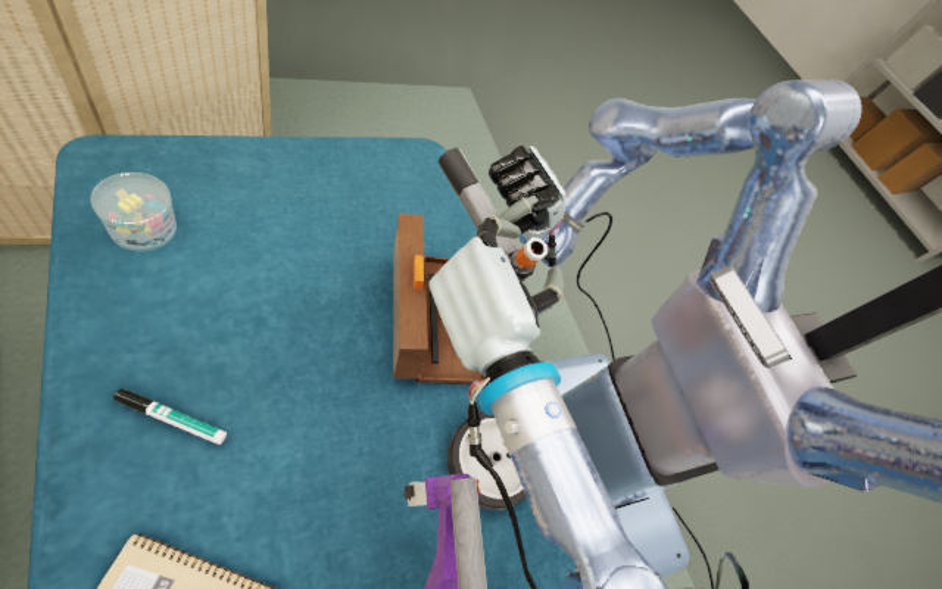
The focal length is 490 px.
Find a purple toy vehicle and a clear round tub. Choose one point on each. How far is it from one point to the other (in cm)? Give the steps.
Purple toy vehicle: at (459, 532), depth ≈ 41.6 cm
Clear round tub: at (146, 206), depth ≈ 71.1 cm
Offset across the image ≈ 56.7 cm
Depth offset = 71.1 - 41.6 = 29.5 cm
Total distance = √(offset across the image² + depth offset²) = √(56.7² + 29.5²) = 63.9 cm
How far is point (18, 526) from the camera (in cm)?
115.4
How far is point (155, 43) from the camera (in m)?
1.151
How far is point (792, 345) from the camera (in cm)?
63.3
